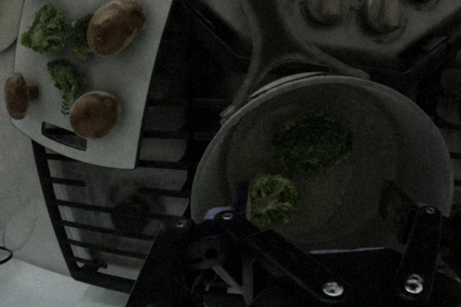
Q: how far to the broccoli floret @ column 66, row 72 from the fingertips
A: 26.8 cm.
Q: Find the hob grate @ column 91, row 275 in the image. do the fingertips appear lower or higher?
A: Higher.
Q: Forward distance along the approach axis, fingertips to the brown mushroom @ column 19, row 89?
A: 7.7 cm.
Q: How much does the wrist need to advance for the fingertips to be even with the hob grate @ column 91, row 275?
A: 13.7 cm.
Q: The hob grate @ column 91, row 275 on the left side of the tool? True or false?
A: True.
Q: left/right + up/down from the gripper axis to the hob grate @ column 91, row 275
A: Left 31.0 cm and down 23.0 cm.
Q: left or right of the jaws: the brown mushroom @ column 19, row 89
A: Left.
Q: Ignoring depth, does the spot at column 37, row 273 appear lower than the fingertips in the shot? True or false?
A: True.
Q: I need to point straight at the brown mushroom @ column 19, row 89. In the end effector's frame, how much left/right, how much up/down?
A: Left 29.0 cm and up 7.1 cm.
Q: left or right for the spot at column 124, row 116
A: Left.
